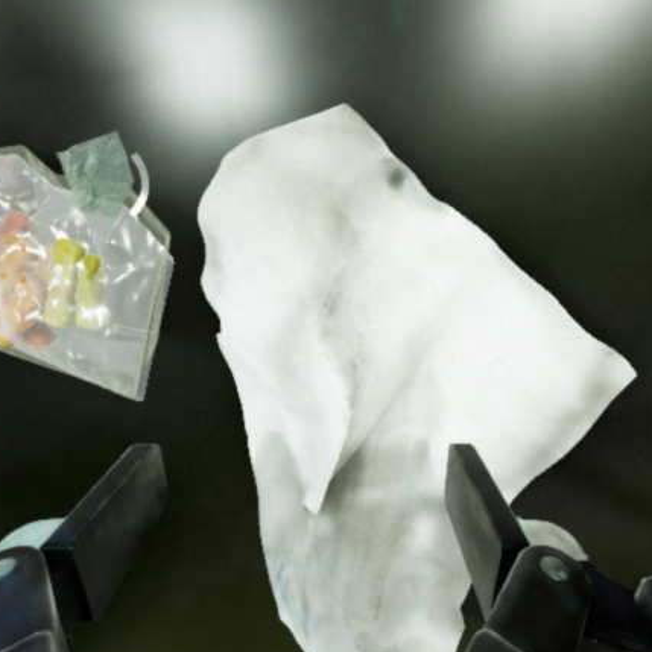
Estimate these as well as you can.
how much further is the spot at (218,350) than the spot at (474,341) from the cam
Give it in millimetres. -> 31
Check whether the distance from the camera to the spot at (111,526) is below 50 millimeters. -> No
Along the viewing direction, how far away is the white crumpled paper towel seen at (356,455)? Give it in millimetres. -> 137
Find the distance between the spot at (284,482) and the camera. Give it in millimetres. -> 143
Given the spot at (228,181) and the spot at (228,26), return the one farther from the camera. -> spot at (228,26)
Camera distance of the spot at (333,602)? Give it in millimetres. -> 123
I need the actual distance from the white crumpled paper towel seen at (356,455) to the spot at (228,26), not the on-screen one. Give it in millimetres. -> 155
